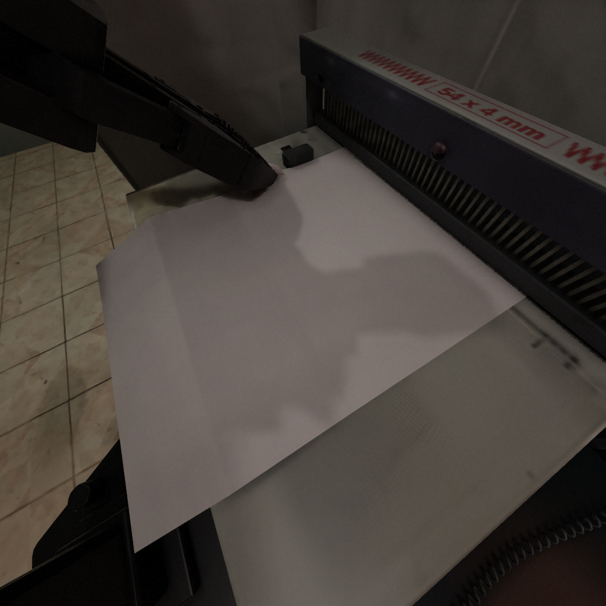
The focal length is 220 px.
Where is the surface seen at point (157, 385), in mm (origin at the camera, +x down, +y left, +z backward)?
(52, 92, -138)

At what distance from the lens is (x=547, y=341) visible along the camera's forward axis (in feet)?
0.438

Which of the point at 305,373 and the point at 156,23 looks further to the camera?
the point at 156,23

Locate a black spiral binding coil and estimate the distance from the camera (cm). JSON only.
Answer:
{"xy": [531, 547], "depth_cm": 14.7}

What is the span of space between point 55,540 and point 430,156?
1026mm

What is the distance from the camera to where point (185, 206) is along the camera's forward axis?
20.8 centimetres

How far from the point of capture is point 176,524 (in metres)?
0.109

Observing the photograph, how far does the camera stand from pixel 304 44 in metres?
0.197

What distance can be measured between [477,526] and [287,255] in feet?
0.595

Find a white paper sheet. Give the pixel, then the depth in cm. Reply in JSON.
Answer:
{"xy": [271, 299], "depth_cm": 15.5}

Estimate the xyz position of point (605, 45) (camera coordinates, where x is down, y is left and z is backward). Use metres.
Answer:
(-0.211, -0.248, -0.178)

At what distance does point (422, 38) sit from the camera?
280mm

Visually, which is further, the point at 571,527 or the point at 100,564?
the point at 100,564

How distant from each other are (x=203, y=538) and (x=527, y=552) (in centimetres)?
65.8

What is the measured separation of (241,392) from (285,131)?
1.993 feet

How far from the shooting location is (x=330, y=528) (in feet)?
0.329

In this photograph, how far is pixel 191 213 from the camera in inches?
7.72

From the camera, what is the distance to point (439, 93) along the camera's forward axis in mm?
134

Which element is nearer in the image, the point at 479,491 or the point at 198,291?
the point at 479,491
